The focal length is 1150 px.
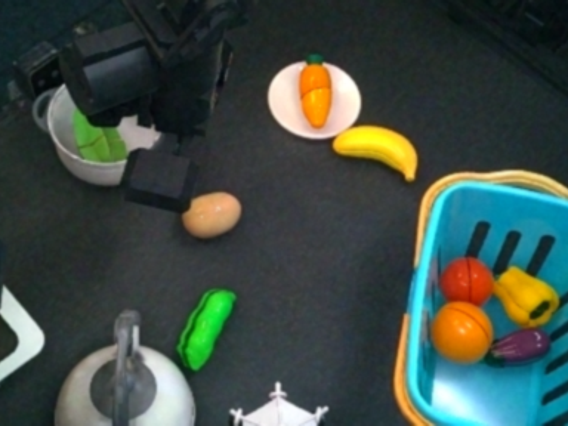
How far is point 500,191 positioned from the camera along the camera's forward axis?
41.11 inches

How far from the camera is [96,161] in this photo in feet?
3.732

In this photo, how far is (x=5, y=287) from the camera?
1058 mm

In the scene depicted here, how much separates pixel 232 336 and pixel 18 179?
10.75 inches

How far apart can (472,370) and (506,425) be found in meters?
0.060

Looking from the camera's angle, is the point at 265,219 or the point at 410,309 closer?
the point at 410,309

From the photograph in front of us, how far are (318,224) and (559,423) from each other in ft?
0.997

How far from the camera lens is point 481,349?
1055 millimetres

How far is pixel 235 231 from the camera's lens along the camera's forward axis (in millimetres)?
1147

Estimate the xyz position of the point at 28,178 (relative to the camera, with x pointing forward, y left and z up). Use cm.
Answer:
(115.7, 25.7, 3.5)

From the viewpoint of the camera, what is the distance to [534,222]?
42.05 inches

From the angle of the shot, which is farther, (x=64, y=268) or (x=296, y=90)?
(x=296, y=90)

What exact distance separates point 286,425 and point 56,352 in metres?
0.319

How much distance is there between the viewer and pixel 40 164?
116.6cm

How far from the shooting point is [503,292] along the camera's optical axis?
110.3 centimetres

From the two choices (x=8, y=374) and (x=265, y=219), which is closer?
(x=8, y=374)

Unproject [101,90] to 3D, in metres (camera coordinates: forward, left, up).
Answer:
(0.883, 0.141, 0.094)

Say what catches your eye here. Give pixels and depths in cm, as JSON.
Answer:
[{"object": "white kettle", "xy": [176, 408], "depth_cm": 99.9}, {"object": "yellow banana", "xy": [352, 139], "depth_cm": 118.0}, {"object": "red toy fruit", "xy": [456, 278], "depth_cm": 108.7}, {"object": "oval toy food", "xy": [212, 215], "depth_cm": 110.9}, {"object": "purple eggplant", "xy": [515, 351], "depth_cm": 107.5}]
